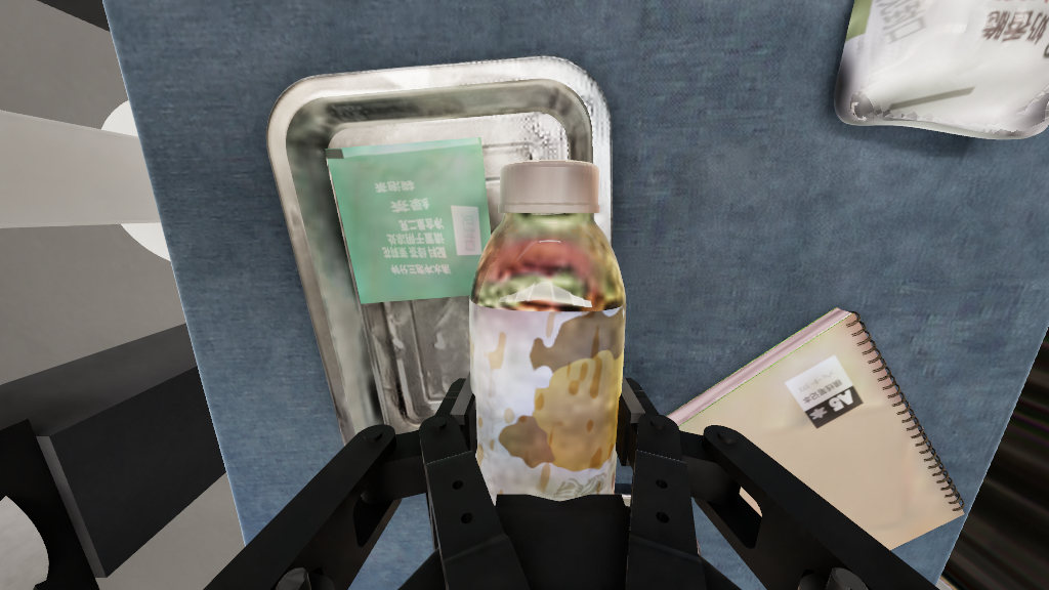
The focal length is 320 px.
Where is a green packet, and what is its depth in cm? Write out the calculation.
Pixel: (393, 219)
Edge pixels: (404, 143), (416, 298)
Size in pixels = sqrt((416 - 404)^2 + (298 - 143)^2) = 155 px
Physical size ≈ 9.0 cm
Depth = focal length * physical size / size in pixels = 320 * 9.0 / 155 = 18.6 cm
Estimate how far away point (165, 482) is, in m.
0.318
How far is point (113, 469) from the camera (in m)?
0.276
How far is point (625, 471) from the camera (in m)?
0.247
